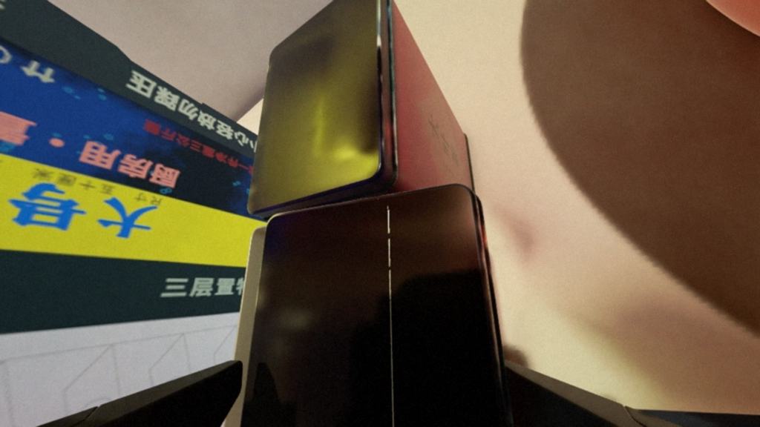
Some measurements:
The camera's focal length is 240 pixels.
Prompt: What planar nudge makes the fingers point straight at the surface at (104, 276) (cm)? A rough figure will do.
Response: left: 19 cm, up: 2 cm

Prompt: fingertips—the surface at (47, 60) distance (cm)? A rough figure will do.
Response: 29 cm

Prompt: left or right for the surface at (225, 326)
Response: left

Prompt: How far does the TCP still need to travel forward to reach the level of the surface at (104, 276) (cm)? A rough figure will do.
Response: 9 cm

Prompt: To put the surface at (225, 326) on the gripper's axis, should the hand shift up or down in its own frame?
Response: down

